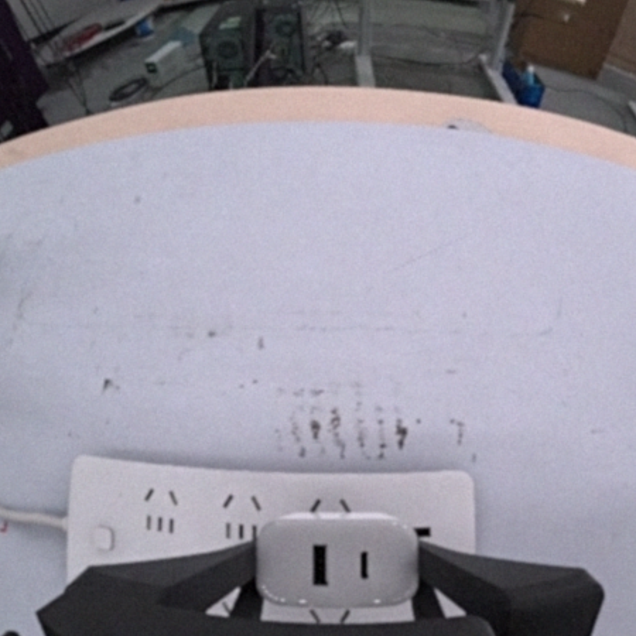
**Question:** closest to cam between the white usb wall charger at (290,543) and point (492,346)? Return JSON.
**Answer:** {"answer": "white usb wall charger at (290,543)"}

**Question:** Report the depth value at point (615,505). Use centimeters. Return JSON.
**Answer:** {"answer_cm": 17.2}

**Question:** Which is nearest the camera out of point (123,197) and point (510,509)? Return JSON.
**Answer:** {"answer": "point (510,509)"}

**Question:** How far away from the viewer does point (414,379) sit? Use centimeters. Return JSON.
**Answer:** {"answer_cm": 21.7}

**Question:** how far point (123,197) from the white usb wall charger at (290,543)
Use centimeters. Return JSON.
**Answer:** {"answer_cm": 30.6}

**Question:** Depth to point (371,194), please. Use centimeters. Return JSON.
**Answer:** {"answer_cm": 28.1}

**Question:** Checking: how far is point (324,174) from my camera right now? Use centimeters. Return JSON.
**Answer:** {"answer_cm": 29.3}

